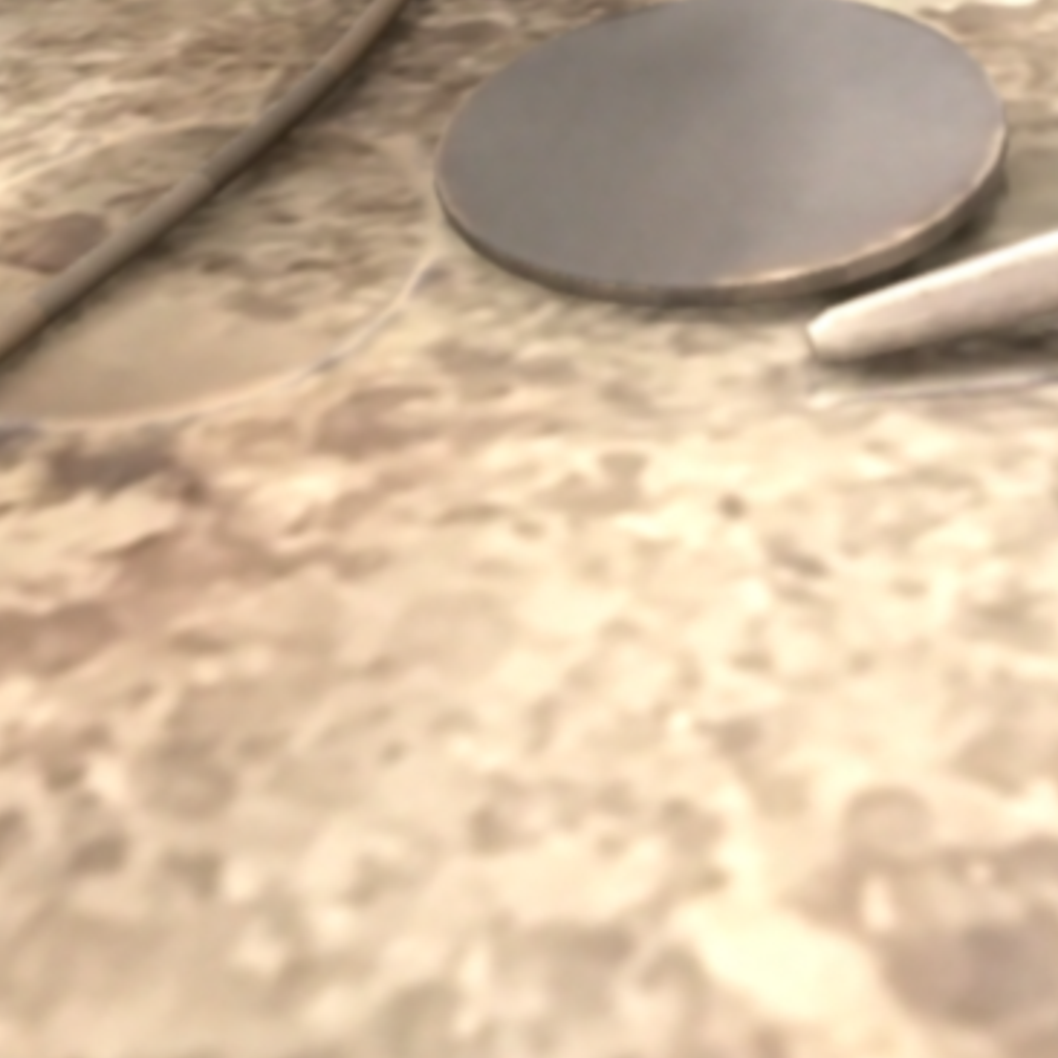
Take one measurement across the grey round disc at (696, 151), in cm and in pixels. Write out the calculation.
Real span ≈ 11.4 cm
Edge pixels: (433, 170), (1005, 130)
Span in pixels = √((1005 - 433)² + (170 - 130)²) = 573 px
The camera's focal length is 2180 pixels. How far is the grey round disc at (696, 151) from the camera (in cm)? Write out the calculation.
Distance = focal length · real span / span in pixels = 2180 · 11.4 / 573 = 43.4 cm
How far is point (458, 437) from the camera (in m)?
0.377
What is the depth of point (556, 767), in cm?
30.9
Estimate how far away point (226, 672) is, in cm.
33.5
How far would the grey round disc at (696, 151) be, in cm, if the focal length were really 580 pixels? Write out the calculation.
Distance = focal length · real span / span in pixels = 580 · 11.4 / 573 = 11.5 cm
